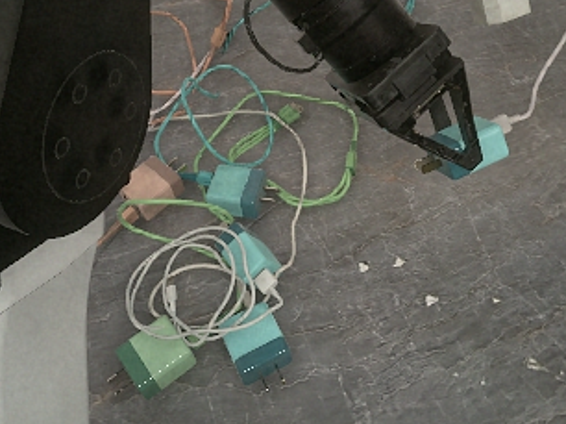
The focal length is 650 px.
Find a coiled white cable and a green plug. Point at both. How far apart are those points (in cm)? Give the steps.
Coiled white cable: at (171, 293), depth ≈ 49.9 cm
Green plug: at (152, 376), depth ≈ 46.6 cm
Offset across the image ≈ 5.2 cm
Depth offset = 49.9 - 46.6 = 3.3 cm
Total distance = sqrt(offset across the image^2 + depth offset^2) = sqrt(5.2^2 + 3.3^2) = 6.2 cm
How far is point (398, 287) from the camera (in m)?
0.523
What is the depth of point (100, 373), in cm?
49.8
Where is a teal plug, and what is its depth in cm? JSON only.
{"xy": [492, 145], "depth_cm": 44.9}
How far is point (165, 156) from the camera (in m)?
0.631
